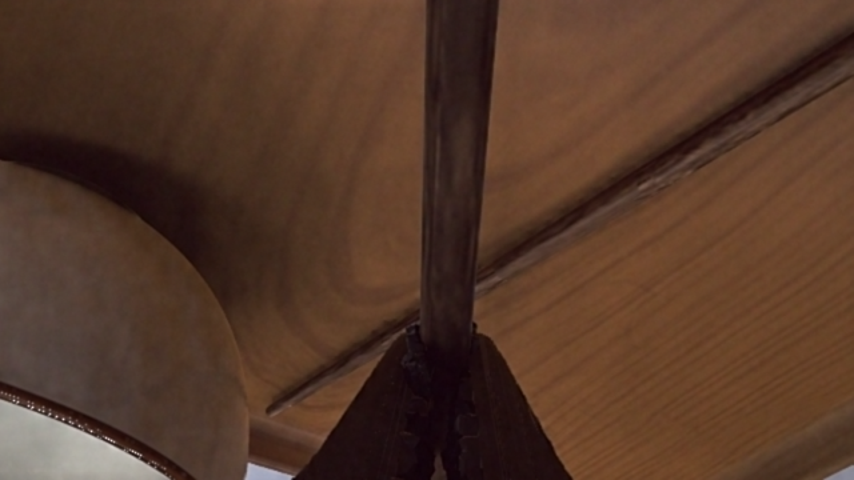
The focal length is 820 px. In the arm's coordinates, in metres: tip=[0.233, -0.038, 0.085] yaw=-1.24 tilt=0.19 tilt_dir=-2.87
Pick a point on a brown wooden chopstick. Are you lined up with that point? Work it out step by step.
Brown wooden chopstick: pixel (642, 179)
Where the gripper would land: (464, 48)
Offset right in the image: about 0.037 m
Offset up in the image: about -0.025 m
Image right, in the arm's axes = (cos(yaw), sin(yaw)) = (cos(-1.24), sin(-1.24)) = (0.325, -0.946)
Image up, in the arm's axes = (-sin(yaw), cos(yaw)) = (0.946, 0.325)
Move = offset right * image right + offset up * image up = 0.037 * (0.325, -0.946) + (-0.025) * (0.946, 0.325) = (-0.012, -0.043) m
Target = tip + move = (0.233, -0.038) + (-0.012, -0.043) = (0.221, -0.081) m
Length of the move = sqrt((-0.012)^2 + (-0.043)^2) = 0.045 m
Lined up (within 0.02 m)? 0.045 >= 0.02, so no
